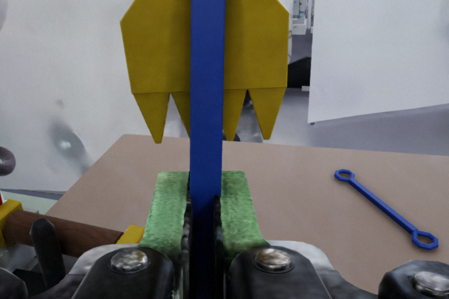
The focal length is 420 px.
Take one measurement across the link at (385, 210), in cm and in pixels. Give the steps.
Physical span ≈ 14.3 cm
Edges: (335, 171), (435, 248)
Span in the image = sqrt((435 - 335)^2 + (248 - 171)^2) = 126 px
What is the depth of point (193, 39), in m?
0.079
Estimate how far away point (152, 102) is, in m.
0.105
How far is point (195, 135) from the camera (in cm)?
8.2
